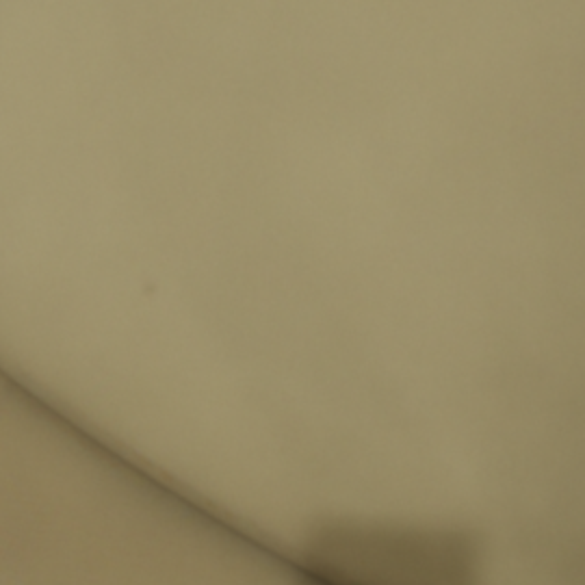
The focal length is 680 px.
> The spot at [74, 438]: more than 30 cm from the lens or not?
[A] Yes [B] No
B
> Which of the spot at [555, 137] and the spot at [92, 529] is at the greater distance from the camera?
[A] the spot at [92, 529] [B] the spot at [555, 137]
A
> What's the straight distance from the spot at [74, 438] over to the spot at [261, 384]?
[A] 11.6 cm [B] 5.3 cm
B
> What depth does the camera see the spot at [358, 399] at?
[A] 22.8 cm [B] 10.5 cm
B
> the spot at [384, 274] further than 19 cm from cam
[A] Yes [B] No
B
